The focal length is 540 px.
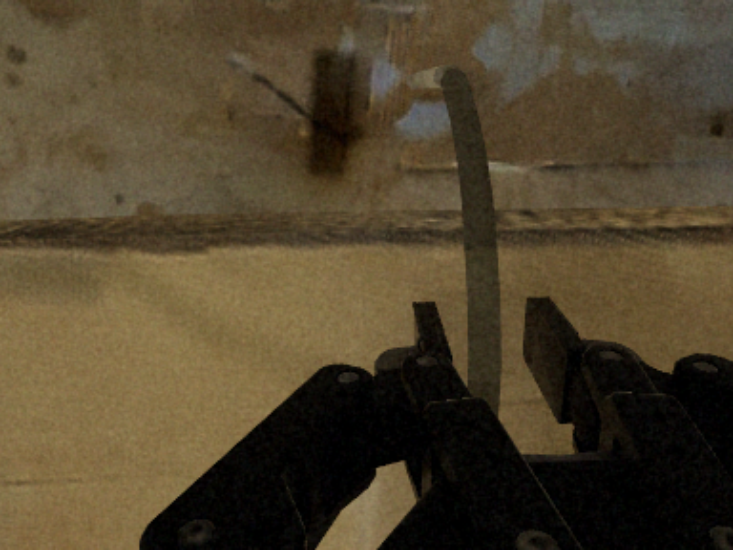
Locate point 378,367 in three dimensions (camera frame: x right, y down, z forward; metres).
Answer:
(0.003, 0.023, 0.133)

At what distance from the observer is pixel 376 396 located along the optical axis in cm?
12.1

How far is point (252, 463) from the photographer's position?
0.091m

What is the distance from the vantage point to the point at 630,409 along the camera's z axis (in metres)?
0.096

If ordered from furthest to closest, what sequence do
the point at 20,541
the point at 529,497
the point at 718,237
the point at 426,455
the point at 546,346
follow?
the point at 20,541
the point at 718,237
the point at 546,346
the point at 426,455
the point at 529,497

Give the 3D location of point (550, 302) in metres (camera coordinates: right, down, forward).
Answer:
(0.055, 0.008, 0.159)

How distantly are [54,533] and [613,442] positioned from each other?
219 millimetres

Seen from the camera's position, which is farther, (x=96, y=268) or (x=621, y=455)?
(x=96, y=268)

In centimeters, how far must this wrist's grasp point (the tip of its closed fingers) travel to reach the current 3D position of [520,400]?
4.0

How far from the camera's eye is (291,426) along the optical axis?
0.101 metres

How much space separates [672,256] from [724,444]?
6.9 centimetres

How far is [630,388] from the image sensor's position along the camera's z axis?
0.109 metres

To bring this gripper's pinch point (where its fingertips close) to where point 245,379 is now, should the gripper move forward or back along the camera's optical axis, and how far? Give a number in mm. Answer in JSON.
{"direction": "forward", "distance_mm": 20}

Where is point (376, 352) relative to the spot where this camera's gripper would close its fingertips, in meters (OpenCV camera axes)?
(-0.032, 0.010, 0.016)

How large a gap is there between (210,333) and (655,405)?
13.7 cm

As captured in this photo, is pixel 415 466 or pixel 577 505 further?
pixel 415 466

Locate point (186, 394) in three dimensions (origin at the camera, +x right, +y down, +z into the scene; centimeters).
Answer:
(-6.4, 4.3, 19.2)

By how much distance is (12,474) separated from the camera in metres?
0.206

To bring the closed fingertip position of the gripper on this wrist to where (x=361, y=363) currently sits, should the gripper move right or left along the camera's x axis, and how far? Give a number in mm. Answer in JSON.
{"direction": "left", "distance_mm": 37}

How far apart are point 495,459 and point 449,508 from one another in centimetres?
1.1

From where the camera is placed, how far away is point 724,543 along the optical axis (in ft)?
0.222

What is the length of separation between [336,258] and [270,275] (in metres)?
0.023

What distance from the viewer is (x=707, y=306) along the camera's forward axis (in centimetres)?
17.8

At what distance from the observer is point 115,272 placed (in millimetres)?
177

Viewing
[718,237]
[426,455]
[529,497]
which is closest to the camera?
[529,497]
